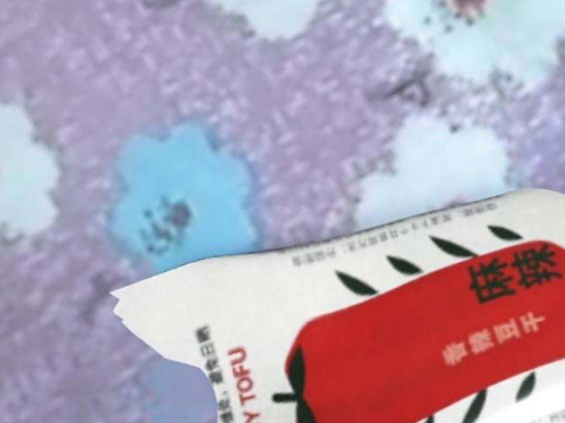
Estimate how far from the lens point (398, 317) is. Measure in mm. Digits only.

424

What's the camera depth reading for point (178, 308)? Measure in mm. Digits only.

430

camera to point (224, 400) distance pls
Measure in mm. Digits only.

427

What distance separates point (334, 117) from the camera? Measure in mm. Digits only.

434

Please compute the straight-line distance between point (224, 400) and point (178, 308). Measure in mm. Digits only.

14

